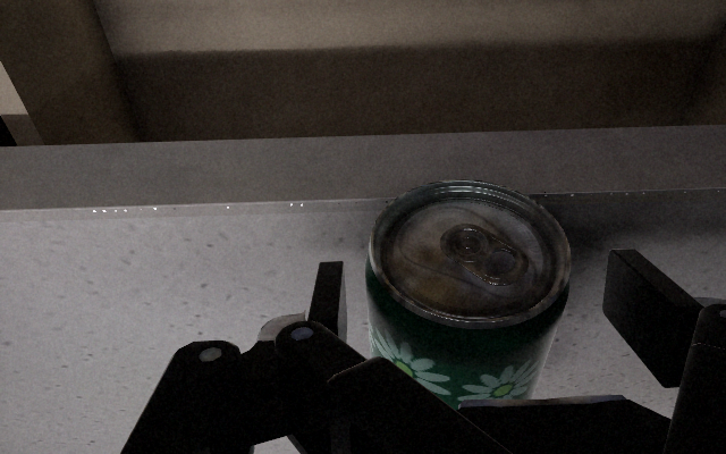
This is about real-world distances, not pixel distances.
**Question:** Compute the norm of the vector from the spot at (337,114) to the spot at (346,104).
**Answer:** Around 0.9 centimeters.

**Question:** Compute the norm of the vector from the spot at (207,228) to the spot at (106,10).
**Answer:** Around 18.4 centimeters.

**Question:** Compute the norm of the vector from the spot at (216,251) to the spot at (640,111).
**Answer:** Around 29.0 centimeters.

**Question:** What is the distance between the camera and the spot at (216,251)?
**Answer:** It's 18.9 centimeters away.

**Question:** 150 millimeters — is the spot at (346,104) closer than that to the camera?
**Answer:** no

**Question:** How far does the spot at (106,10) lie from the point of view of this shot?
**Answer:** About 29.2 centimeters from the camera.

